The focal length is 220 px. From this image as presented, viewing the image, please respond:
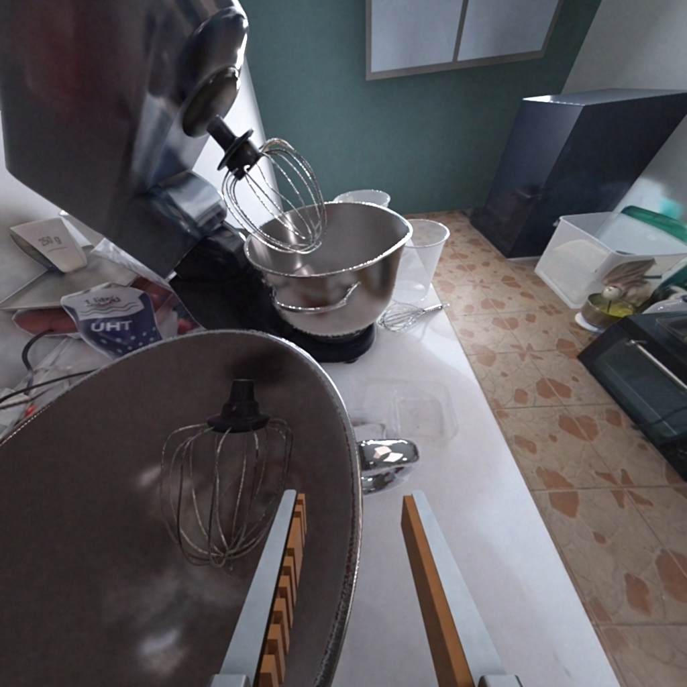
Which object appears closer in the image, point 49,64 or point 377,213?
point 49,64

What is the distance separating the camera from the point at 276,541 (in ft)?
0.20

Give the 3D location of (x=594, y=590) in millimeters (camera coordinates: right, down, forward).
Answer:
(788, 774, 701)

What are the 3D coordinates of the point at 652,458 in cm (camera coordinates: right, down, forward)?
(125.7, 46.8, 90.9)

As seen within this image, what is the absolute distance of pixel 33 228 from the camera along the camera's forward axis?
413 mm

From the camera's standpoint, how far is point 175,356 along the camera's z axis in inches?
7.55

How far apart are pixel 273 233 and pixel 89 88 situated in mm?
198

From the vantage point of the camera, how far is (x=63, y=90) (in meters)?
0.18

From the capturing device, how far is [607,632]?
25.51 inches

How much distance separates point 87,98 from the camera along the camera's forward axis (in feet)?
0.60

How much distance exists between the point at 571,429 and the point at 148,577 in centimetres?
145.4

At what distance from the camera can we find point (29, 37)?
161 mm

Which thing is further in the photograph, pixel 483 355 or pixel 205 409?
pixel 483 355

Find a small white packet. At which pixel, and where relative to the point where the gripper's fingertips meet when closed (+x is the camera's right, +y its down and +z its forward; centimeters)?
[51, 236], offset (-56.7, -26.5, 35.2)

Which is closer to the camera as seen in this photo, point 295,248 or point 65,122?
point 65,122

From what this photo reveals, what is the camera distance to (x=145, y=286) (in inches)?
18.03

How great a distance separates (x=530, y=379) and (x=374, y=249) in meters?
1.27

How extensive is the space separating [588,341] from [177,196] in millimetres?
1924
